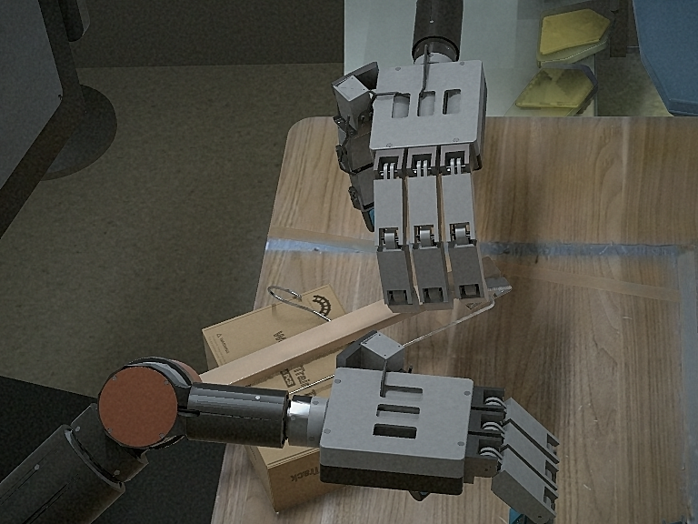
The wooden bar at (266, 360) closer than the surface at (245, 419)?
No

Could you work out the distance between the surface at (314, 86) and the wooden bar at (266, 360)? Reply in plain English.
Straight-line distance, the surface at (314, 86) to the wooden bar at (266, 360): 1.82 m.

Is the surface at (341, 258) nearer the camera than the surface at (314, 86), or is it the reverse? Use a full sentence.
Of the surface at (341, 258) and the surface at (314, 86), the lower depth value goes to the surface at (341, 258).

Distance between the surface at (686, 256) and the surface at (144, 430) please
Use a full sentence.
The direct distance between the surface at (686, 256) and the surface at (144, 430) works out to 0.75 m.

Please give distance of the surface at (590, 328) from the surface at (318, 233). Use a full sentence.
A string stretched from the surface at (590, 328) to the surface at (318, 233) would measure 0.33 m.

Hey, which is nearer the camera, the surface at (686, 256) or the surface at (144, 430)? Use a full sentence.
When the surface at (686, 256) and the surface at (144, 430) are compared by distance to the camera, the closer is the surface at (144, 430).

From the camera, how far is the surface at (318, 233)? Use a full sentence.
The camera sees the surface at (318, 233) at a depth of 2.17 m.

the depth at the surface at (590, 328)? Use a full sentence.
The estimated depth of the surface at (590, 328) from the camera is 2.03 m.

